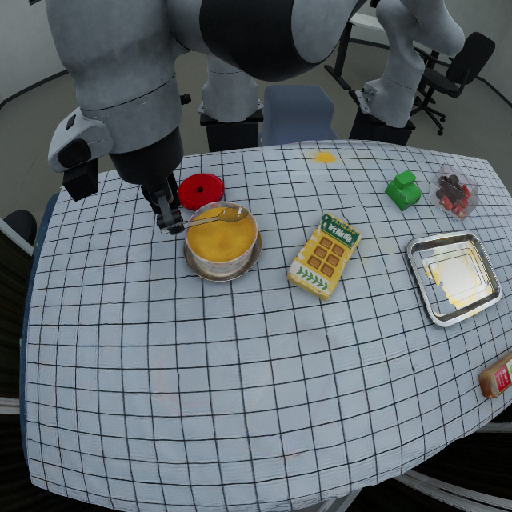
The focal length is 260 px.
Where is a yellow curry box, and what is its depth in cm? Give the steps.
Pixel: (327, 245)
Edges: (304, 244), (344, 267)
Size in pixels = √((344 − 304)² + (267 − 244)²) = 46 px
True size ≈ 7.9 cm
Distance = focal length × true size ÷ size in pixels = 260 × 7.9 ÷ 46 = 44.7 cm
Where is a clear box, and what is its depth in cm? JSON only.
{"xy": [448, 185], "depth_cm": 47.0}
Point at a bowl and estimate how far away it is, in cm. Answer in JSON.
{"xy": [240, 258], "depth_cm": 39.4}
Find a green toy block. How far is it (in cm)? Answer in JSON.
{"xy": [402, 189], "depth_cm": 50.1}
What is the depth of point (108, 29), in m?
0.101
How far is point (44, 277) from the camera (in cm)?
42.7
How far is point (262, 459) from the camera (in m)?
0.306
